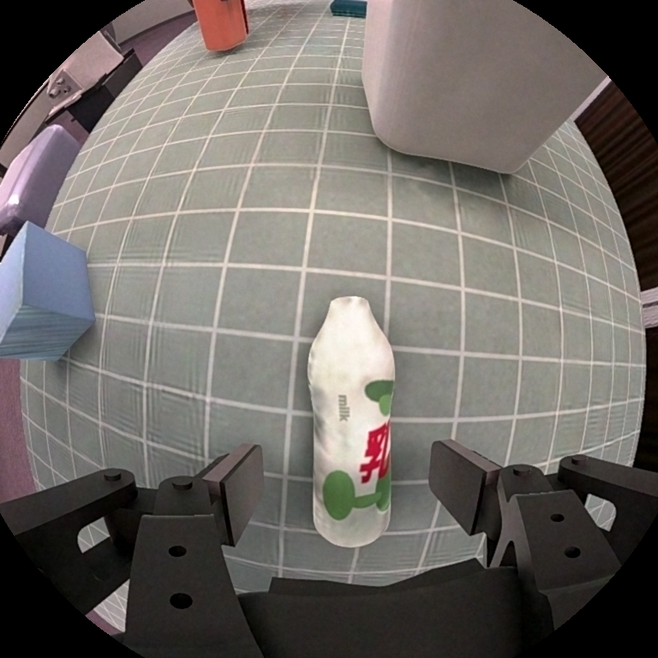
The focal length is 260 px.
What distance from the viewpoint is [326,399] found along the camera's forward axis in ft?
0.33

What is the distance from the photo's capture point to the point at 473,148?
0.421 ft

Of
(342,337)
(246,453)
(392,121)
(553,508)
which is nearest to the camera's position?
(553,508)

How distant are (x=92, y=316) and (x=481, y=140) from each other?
298mm

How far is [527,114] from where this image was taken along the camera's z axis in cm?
8.4

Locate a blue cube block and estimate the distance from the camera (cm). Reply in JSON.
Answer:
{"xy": [51, 280], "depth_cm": 9.9}

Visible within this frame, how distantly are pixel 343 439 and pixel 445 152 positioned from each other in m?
0.19

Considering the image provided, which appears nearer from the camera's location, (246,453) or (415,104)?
(246,453)

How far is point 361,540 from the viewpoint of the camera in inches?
3.44

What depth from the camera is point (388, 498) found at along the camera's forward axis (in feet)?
0.32

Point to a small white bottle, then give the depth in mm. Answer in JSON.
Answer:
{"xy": [366, 382], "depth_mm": 96}

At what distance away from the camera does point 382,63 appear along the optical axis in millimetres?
90

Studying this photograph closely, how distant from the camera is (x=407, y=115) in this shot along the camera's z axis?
11.2cm

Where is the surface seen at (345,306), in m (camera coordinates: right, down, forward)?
(0.007, -0.010, 0.109)

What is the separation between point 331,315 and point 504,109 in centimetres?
16.0

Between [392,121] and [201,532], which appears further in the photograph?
[392,121]

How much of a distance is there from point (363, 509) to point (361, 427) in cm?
3.7

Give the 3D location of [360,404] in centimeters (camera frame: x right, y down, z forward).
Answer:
(1.2, 2.9, 9.6)

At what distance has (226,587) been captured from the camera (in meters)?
0.02
